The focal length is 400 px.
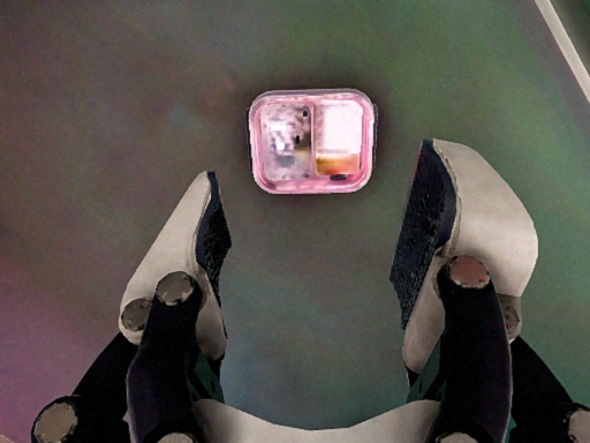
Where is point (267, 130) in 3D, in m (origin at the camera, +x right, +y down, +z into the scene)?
(-0.010, -0.034, 0.150)

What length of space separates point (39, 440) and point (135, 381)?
2.6 centimetres

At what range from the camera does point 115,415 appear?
84mm

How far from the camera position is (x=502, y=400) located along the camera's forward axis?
62 mm

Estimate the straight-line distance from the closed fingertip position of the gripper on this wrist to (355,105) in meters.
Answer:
0.033

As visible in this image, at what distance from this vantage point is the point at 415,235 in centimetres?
11.0

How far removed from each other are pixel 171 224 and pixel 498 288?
81 millimetres

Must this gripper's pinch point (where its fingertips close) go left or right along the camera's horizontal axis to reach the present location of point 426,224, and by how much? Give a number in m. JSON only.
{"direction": "right", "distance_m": 0.027}

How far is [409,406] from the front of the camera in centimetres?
6.9

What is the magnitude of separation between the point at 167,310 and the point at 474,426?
0.057m

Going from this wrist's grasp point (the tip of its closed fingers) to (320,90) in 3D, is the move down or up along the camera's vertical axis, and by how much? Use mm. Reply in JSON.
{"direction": "up", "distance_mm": 31}

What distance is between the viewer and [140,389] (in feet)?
0.212

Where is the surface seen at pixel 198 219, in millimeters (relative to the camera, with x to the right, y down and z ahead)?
(-25, 0, 106)

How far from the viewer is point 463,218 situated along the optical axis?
0.270 feet

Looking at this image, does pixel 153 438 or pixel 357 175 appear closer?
pixel 153 438

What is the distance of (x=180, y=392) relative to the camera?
65 millimetres

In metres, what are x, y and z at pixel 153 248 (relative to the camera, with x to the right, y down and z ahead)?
(-0.036, 0.007, 0.102)

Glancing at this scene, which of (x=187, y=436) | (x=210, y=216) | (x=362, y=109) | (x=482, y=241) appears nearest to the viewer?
(x=187, y=436)

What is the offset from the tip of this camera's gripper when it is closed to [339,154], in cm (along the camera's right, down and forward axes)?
(1.1, -1.0, 2.2)

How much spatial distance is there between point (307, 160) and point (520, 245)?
0.290ft

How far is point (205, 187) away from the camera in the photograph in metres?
0.114

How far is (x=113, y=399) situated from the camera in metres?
0.085

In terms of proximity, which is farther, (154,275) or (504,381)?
(154,275)

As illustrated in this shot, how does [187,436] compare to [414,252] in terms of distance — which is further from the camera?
[414,252]

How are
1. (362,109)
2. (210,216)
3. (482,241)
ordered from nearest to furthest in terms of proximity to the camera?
1. (482,241)
2. (210,216)
3. (362,109)
